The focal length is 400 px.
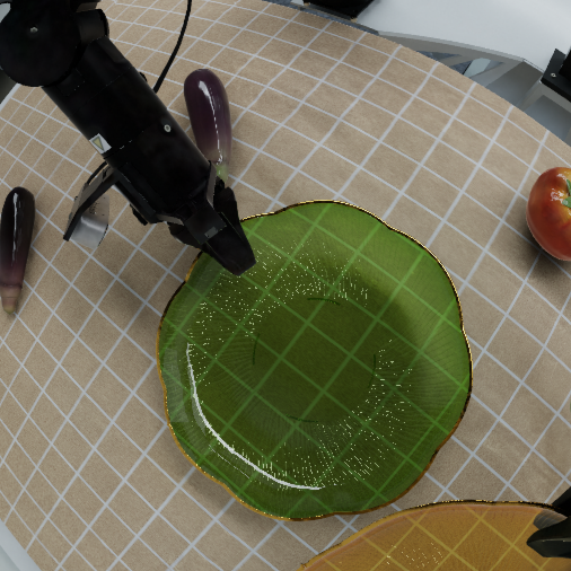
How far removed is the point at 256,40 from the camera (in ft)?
1.49

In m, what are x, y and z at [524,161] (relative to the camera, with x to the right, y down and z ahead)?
(0.251, -0.135, 0.364)

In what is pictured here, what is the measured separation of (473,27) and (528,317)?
0.37 m

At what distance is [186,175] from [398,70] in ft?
0.98

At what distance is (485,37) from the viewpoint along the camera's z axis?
41.2 centimetres

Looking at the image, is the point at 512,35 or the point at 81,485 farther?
the point at 512,35

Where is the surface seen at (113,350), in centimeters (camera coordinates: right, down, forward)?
(-17.4, 6.4, 38.0)

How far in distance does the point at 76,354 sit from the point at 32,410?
0.303 ft

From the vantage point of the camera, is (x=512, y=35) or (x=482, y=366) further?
(x=512, y=35)

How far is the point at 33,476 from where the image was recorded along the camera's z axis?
359mm

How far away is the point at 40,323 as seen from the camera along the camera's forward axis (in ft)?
1.32

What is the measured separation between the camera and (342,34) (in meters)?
0.43

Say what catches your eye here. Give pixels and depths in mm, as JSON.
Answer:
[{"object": "green clear plate", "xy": [299, 352], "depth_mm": 330}, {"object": "dark black eggplant", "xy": [14, 243], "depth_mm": 399}, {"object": "purple eggplant", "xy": [214, 140], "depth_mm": 382}]

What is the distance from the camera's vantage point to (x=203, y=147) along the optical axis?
38.4 centimetres

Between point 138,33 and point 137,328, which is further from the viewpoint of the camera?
point 138,33

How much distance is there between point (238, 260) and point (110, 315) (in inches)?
6.42

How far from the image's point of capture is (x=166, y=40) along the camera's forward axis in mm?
482

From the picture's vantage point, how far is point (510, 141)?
0.37 meters
